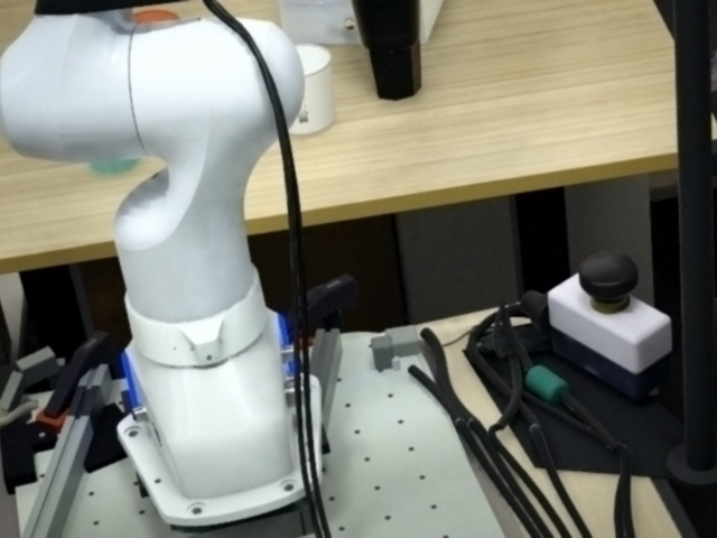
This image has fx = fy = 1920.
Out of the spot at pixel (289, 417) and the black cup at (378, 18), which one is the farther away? the black cup at (378, 18)
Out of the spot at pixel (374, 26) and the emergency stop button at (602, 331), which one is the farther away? the spot at pixel (374, 26)
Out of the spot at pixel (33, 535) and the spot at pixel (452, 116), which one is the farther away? the spot at pixel (452, 116)
